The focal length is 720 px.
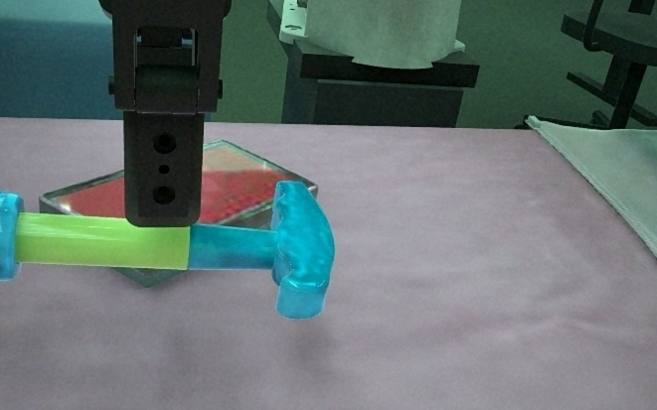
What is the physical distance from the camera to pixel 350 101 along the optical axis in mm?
652

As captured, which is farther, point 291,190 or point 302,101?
point 302,101

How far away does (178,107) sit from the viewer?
0.174 m

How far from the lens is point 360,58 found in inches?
25.26

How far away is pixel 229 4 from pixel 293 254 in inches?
4.07

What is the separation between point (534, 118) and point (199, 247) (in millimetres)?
413

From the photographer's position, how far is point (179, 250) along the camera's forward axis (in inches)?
10.23

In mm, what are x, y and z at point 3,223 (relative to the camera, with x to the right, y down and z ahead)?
(-108, 6, 240)

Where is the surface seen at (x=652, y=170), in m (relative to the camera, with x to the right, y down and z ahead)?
(0.235, -0.025, 0.523)

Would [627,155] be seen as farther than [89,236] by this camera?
Yes

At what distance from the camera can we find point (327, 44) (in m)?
0.653

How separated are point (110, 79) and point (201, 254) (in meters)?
0.103

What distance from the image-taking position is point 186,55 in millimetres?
254

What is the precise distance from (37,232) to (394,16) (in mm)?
450

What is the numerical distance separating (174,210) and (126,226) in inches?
2.24

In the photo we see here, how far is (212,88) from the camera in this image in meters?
0.172

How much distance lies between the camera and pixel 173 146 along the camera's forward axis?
200 mm

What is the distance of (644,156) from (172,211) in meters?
0.439

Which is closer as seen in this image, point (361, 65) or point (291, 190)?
point (291, 190)

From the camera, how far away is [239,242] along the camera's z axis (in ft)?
0.874

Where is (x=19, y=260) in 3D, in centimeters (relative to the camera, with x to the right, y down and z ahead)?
(-10.8, 1.9, 25.1)

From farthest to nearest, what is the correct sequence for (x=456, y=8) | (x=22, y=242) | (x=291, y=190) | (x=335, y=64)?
(x=456, y=8) > (x=335, y=64) > (x=291, y=190) > (x=22, y=242)

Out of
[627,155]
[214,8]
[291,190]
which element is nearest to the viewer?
[214,8]
